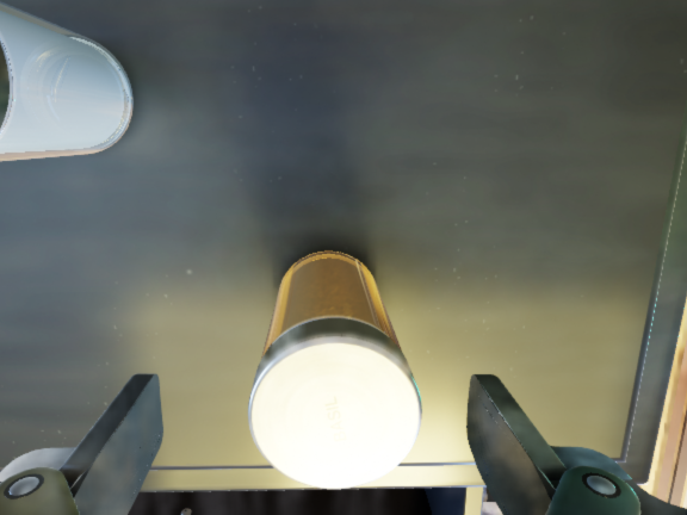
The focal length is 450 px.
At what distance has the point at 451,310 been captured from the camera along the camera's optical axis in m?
0.207

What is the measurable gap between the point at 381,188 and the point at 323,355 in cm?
9.9

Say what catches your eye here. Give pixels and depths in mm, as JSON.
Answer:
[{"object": "glass jar", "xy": [79, 87], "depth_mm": 132}]

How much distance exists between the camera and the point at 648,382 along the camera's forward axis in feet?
0.744

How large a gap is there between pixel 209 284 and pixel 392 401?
11.3 cm

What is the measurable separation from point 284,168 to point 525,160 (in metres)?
0.100

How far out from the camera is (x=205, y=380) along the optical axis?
0.210 metres

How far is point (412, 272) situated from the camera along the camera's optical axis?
0.661ft

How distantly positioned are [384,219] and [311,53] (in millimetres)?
73

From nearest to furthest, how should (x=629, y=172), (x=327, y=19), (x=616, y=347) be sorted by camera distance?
(x=327, y=19), (x=629, y=172), (x=616, y=347)

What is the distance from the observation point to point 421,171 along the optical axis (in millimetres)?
190

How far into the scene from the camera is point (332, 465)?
0.387 feet

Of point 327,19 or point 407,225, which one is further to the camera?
point 407,225

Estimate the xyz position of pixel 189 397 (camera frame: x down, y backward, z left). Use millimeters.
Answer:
(67, -212, 74)

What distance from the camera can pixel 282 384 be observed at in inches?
4.37

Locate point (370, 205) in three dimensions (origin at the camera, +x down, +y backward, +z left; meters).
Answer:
(-0.022, -0.192, -0.011)

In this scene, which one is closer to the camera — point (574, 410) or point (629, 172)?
point (629, 172)

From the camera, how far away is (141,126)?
0.179 metres
